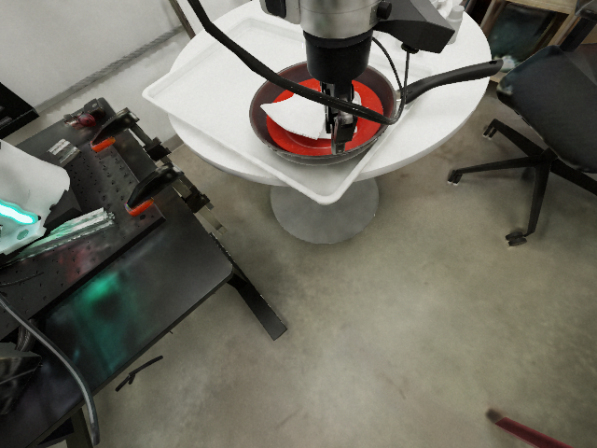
Find the distance between the office chair at column 545, row 84 and the camera. Measure in mm. Answer: 822
How far off is the clamp at column 94, row 109 from whoever took this picture (mm)? Answer: 522
How far is it from the clamp at column 94, row 109 over to the cable at column 56, row 353 (mm)? Answer: 502
